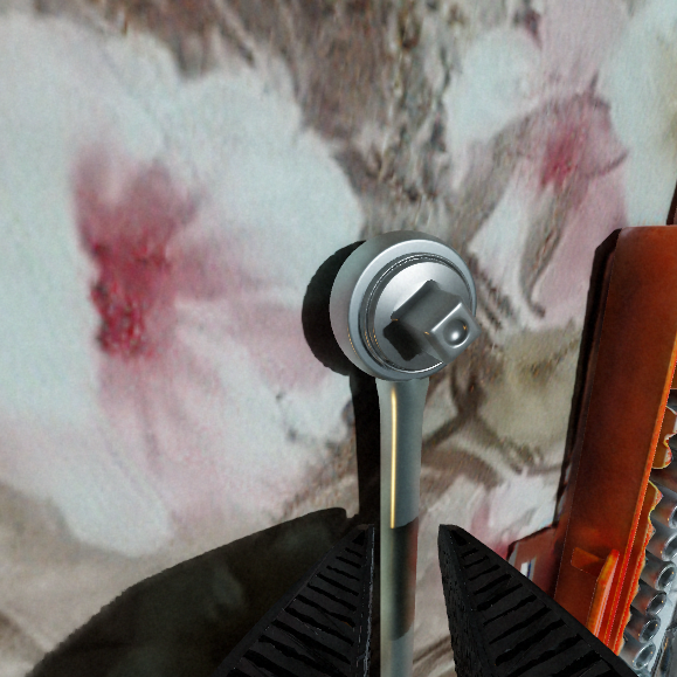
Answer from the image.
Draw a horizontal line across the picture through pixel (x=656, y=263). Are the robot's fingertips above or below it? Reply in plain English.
In the picture, the robot's fingertips are below pixel (x=656, y=263).
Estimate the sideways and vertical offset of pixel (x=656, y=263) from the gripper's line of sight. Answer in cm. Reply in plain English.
6.8 centimeters right and 5.9 centimeters up to line up with pixel (x=656, y=263).
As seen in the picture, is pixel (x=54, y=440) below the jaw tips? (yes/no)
No.
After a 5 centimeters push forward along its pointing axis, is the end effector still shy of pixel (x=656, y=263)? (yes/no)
No
